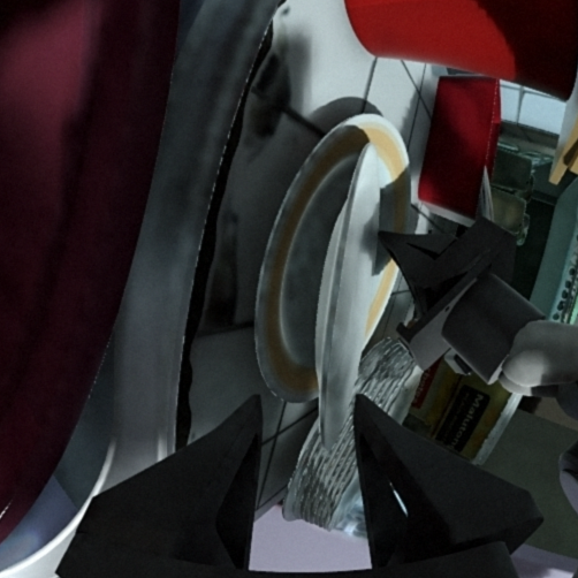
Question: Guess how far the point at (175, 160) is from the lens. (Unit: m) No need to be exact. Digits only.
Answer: 0.10

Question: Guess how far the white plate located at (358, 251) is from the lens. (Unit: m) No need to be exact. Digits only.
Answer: 0.23

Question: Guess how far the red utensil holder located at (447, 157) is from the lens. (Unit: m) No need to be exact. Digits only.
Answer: 0.29

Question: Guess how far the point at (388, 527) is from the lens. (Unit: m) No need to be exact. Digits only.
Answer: 0.07

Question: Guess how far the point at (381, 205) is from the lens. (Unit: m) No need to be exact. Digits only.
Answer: 0.24

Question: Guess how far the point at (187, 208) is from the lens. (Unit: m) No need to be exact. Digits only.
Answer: 0.11

